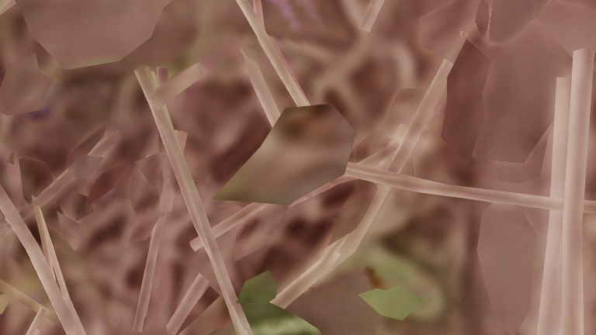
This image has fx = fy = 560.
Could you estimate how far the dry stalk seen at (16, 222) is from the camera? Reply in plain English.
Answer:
The range from the camera to the dry stalk seen at (16, 222) is 162 millimeters.
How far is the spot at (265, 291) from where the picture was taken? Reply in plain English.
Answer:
Judging by eye, the spot at (265, 291) is 158 millimeters from the camera.
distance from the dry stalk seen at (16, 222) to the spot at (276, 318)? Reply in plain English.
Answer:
The direct distance between the dry stalk seen at (16, 222) and the spot at (276, 318) works out to 81 millimeters.
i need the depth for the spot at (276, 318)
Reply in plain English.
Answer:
Along the camera's viewing axis, the spot at (276, 318) is 166 millimeters out.
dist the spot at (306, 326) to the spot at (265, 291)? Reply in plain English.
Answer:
The distance from the spot at (306, 326) to the spot at (265, 291) is 18 millimeters.
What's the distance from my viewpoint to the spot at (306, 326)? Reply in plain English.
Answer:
The distance from the camera to the spot at (306, 326) comes out to 165 millimeters.
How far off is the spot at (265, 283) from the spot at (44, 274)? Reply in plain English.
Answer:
distance from the spot at (44, 274) to the spot at (265, 283) is roughly 66 millimeters
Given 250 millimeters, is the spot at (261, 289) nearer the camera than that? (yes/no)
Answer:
yes
